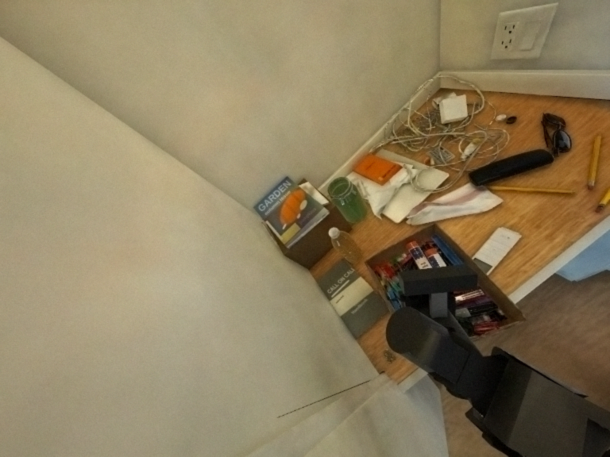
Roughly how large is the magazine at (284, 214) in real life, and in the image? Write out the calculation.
Actual span ≈ 16.8 cm
Edge pixels: (270, 227), (308, 194)
Span in the image = sqrt((308 - 270)^2 + (227 - 194)^2) = 50 px
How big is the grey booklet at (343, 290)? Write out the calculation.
Actual span ≈ 20.6 cm
Edge pixels: (327, 271), (373, 324)
Span in the image = sqrt((373 - 327)^2 + (324 - 271)^2) = 70 px
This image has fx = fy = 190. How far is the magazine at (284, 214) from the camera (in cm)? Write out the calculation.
Depth = focal length * actual span / span in the image = 190 * 16.8 / 50 = 63.8 cm
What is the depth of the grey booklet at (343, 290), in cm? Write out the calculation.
Depth = focal length * actual span / span in the image = 190 * 20.6 / 70 = 55.9 cm
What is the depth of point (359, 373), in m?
0.38
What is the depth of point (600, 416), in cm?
13.5
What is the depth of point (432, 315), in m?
0.28
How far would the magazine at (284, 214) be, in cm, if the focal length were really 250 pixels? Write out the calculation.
Depth = focal length * actual span / span in the image = 250 * 16.8 / 50 = 84.0 cm
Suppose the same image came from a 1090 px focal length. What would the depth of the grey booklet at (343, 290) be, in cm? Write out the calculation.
Depth = focal length * actual span / span in the image = 1090 * 20.6 / 70 = 320.8 cm
